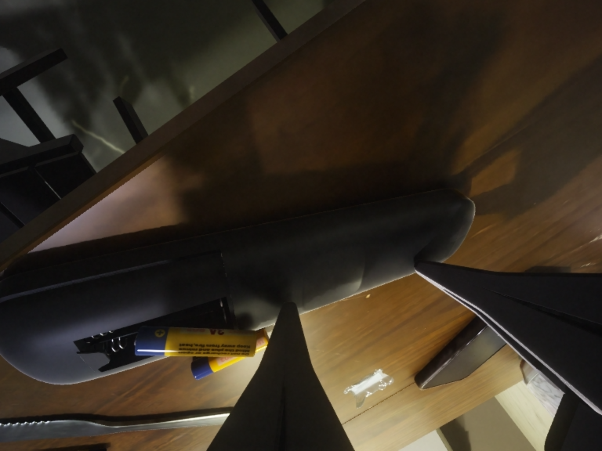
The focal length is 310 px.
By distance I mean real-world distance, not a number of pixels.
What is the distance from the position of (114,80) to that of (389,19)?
81.7cm

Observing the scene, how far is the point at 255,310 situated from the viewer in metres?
0.123

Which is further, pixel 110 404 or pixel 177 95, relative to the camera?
pixel 177 95

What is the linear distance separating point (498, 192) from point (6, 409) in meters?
0.269

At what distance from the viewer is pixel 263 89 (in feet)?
0.311

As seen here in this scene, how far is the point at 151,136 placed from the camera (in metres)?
0.107

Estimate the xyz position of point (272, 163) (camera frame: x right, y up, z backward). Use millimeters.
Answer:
(-10, 22, -112)

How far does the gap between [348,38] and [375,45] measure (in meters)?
0.010

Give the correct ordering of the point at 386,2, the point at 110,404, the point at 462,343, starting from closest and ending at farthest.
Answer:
the point at 386,2 < the point at 110,404 < the point at 462,343

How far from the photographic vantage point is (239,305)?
0.384 ft

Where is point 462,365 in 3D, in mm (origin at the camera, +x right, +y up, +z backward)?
(168, -146, -326)

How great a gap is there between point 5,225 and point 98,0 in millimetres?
508

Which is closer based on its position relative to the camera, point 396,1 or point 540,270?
point 396,1

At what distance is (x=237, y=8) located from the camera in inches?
27.93

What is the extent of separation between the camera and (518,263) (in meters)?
0.241

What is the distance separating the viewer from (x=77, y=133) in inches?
29.83

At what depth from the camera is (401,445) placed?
1.944ft
